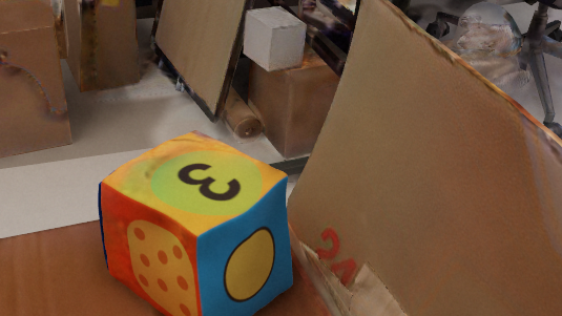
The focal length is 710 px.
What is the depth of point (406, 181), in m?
0.40
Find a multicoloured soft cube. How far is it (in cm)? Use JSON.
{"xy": [188, 207], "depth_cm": 37.0}
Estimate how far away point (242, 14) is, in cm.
170.7
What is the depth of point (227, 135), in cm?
192.6
